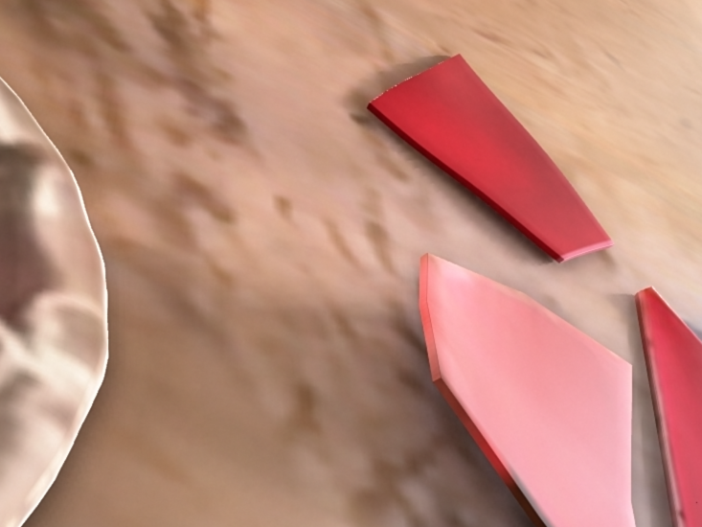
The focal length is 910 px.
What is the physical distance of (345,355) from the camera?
0.129m

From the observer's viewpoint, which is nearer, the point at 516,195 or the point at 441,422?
the point at 441,422

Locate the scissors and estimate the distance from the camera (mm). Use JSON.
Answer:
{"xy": [6, 340], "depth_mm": 84}

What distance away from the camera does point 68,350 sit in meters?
0.087

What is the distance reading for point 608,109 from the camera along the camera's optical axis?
0.229m

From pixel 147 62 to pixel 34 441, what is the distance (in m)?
0.079

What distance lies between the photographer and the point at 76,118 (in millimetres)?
128

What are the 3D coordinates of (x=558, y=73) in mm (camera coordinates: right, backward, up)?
(51, -226, 47)

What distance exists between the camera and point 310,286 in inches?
5.25

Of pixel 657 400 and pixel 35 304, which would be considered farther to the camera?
pixel 657 400

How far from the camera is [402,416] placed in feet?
0.420

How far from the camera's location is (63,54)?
13.4 centimetres

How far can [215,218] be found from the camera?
131mm

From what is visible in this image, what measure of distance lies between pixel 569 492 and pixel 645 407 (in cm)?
3.8

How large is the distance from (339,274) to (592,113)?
11.1 centimetres

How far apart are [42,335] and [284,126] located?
76 millimetres

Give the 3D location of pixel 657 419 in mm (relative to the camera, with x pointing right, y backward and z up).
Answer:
(53, -160, -27)

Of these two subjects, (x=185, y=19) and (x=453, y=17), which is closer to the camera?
(x=185, y=19)
